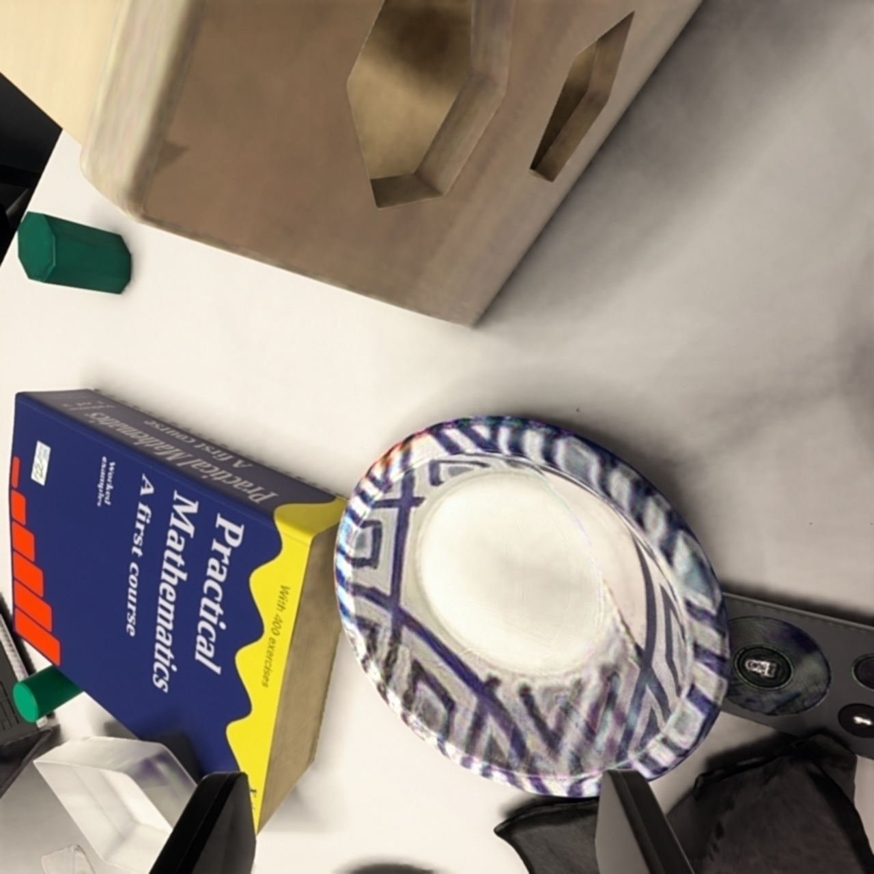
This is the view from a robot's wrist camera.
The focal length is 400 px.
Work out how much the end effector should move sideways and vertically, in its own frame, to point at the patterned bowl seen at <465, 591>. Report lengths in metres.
0.016m to the right and 0.031m down
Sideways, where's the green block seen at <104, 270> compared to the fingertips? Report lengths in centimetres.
20.0cm to the left
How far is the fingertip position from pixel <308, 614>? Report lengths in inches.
5.1in
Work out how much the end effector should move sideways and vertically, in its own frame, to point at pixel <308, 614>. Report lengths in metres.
0.059m to the left and 0.041m down
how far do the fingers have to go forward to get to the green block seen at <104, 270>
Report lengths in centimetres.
19.4cm
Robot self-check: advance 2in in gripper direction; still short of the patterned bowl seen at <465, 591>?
yes
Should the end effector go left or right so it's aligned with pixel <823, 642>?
right
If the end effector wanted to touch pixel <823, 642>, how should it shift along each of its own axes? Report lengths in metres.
0.134m to the right, 0.015m down and 0.055m forward
